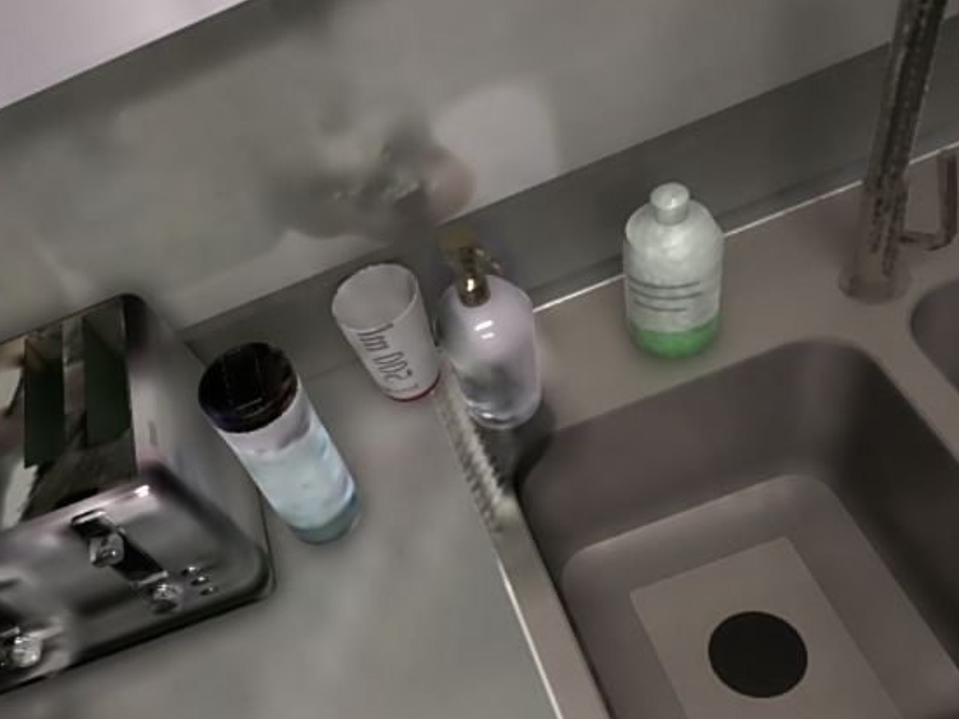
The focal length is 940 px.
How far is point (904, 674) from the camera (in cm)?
76.5
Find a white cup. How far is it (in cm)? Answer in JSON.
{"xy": [375, 326], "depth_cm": 83.2}
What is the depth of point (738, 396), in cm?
79.4
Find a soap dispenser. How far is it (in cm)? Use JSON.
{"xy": [509, 396], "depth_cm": 75.0}
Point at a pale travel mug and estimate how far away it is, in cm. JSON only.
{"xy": [296, 437], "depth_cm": 67.0}
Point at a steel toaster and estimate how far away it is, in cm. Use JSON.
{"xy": [16, 538], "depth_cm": 63.9}
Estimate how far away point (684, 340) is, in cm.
76.0
